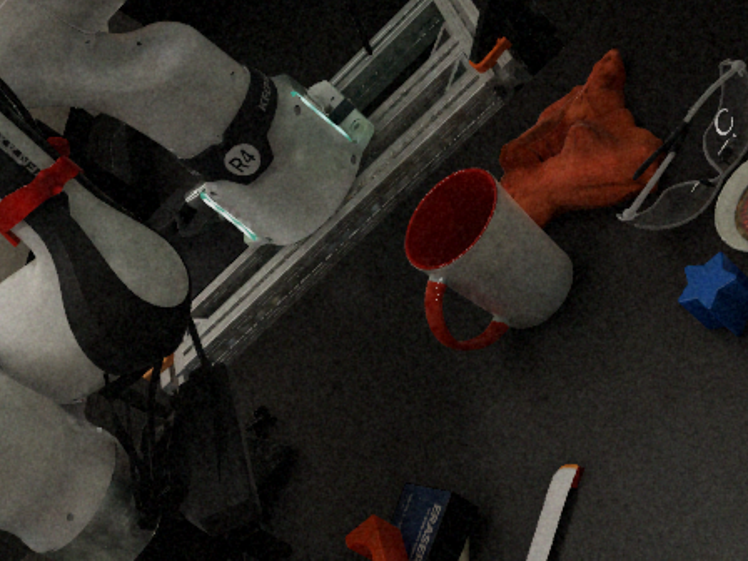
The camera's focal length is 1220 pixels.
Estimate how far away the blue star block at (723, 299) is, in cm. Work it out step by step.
Actual size ≈ 5.3 cm
Edge pixels: (688, 265), (746, 322)
Size in the image = √((746 − 688)² + (322 − 265)²) = 81 px
Depth = focal length × actual size / size in the image = 1220 × 5.3 / 81 = 79.8 cm
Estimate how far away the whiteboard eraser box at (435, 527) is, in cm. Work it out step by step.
Actual size ≈ 5.8 cm
Edge pixels: (394, 511), (466, 539)
Size in the image = √((466 − 394)² + (539 − 511)²) = 77 px
Depth = focal length × actual size / size in the image = 1220 × 5.8 / 77 = 91.9 cm
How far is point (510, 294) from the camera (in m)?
0.918
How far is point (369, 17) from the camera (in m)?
1.491
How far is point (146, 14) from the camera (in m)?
1.801
